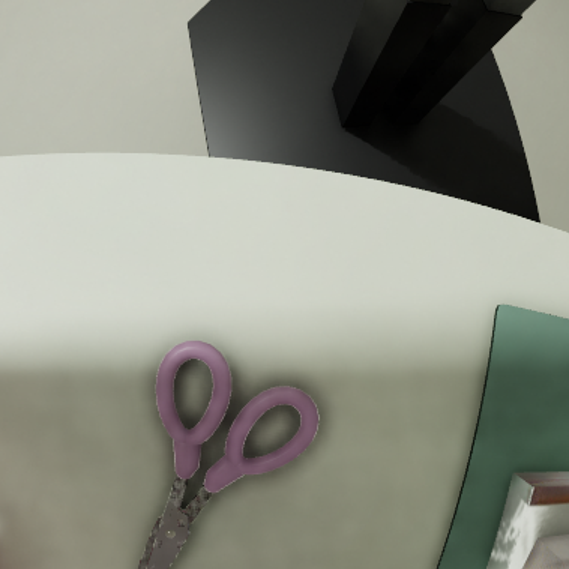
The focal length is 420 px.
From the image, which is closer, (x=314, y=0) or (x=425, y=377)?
(x=425, y=377)

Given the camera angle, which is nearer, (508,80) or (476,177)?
(476,177)

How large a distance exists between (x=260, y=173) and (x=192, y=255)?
0.145 ft

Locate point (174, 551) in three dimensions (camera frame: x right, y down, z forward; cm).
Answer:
(-5.0, 12.1, 15.8)

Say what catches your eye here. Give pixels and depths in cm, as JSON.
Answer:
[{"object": "pink handled scissors", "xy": [152, 562], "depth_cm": 15.7}, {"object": "white product box", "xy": [523, 515], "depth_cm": 15.3}]

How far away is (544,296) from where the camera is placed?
0.18 meters

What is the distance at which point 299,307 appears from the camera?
16.9 centimetres

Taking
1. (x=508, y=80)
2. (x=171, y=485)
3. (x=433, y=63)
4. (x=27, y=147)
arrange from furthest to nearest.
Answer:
(x=508, y=80)
(x=27, y=147)
(x=433, y=63)
(x=171, y=485)

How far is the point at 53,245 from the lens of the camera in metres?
0.16

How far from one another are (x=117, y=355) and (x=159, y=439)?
0.04 meters

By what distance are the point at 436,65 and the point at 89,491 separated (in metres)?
0.59

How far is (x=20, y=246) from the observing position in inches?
6.39

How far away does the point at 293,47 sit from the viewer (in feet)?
2.26

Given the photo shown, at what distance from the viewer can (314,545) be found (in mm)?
166

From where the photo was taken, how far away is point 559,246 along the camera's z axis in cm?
17.9

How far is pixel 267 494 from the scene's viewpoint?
16.6cm

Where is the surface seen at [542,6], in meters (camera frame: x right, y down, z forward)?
(0.862, -0.978, 1.009)

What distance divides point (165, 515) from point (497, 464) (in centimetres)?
16.0
